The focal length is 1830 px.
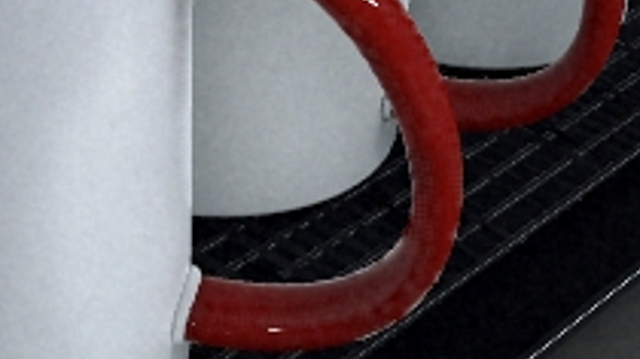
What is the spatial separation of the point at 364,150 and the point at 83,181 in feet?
0.38

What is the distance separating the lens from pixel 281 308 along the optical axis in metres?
0.30

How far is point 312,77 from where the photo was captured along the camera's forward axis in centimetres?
34.9

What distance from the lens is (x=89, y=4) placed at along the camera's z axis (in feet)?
0.82

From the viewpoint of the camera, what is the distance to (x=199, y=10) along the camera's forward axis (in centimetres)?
33.6

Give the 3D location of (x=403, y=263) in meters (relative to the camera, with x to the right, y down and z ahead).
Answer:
(0.013, 0.013, 0.290)

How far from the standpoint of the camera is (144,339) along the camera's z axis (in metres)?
0.29

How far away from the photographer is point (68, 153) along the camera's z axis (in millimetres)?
261

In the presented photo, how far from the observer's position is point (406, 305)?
0.29m

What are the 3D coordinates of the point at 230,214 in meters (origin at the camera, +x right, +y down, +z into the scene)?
(-0.018, 0.007, 0.358)

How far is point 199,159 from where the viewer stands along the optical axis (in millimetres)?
351

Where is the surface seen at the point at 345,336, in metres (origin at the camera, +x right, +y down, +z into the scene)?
(0.004, 0.025, 0.297)

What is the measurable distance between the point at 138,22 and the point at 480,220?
130mm

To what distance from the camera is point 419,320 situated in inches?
13.68
